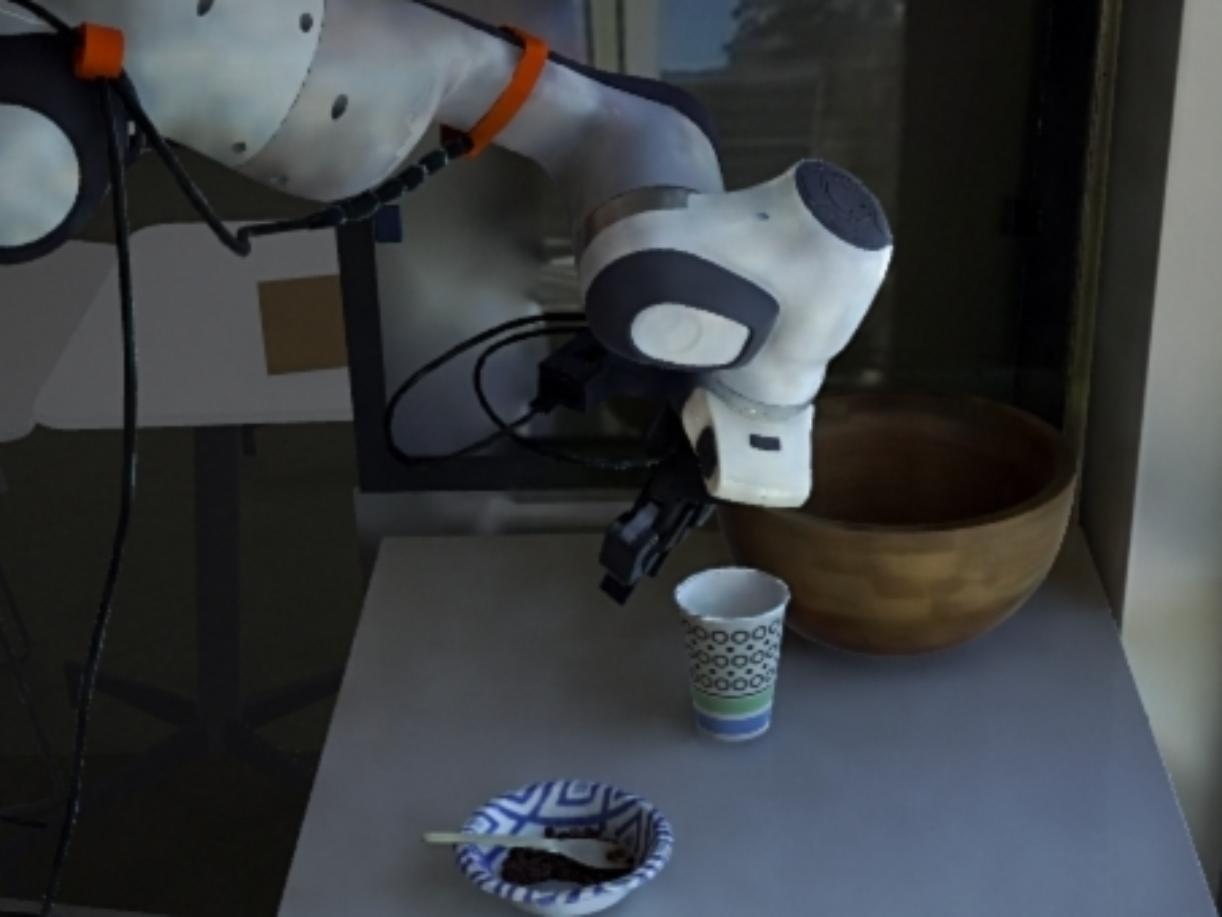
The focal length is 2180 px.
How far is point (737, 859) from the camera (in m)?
1.568
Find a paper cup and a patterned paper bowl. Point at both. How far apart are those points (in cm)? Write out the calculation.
Paper cup: at (718, 645), depth ≈ 165.4 cm
Patterned paper bowl: at (646, 845), depth ≈ 154.4 cm
Gap in the image plane ≈ 15.6 cm
Depth gap = 165.4 - 154.4 = 11.0 cm
Total distance = √(gap in the image plane² + depth gap²) = √(15.6² + 11.0²) = 19.1 cm
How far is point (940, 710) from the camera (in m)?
1.746
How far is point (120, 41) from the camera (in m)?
1.002
